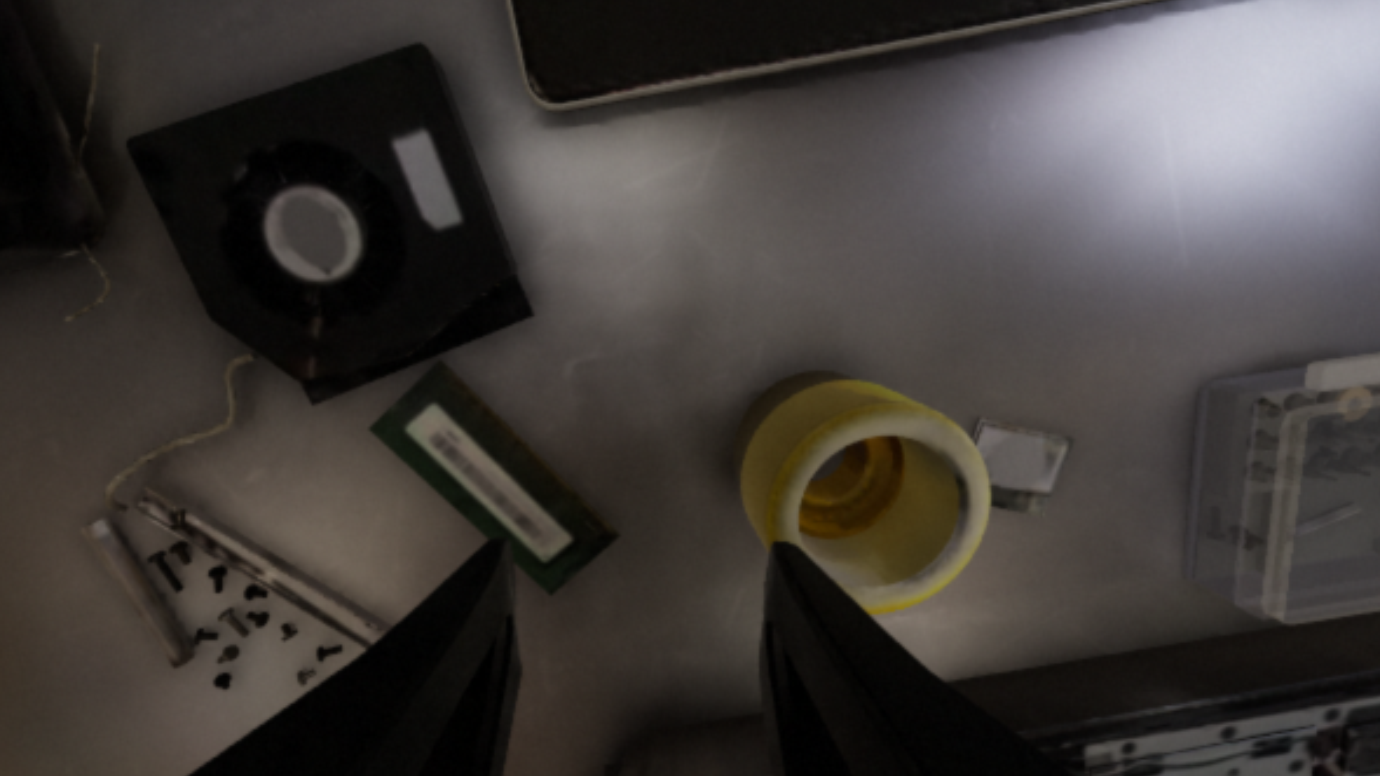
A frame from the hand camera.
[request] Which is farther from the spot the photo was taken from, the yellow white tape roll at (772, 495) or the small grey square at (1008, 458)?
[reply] the small grey square
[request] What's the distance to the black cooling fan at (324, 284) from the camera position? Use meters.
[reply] 0.133 meters
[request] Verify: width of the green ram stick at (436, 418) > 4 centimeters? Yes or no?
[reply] no
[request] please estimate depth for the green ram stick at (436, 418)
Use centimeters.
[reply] 15.2 centimeters
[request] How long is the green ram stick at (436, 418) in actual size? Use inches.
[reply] 2.7 inches
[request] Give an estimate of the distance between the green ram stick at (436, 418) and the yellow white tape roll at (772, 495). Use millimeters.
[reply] 87 millimeters
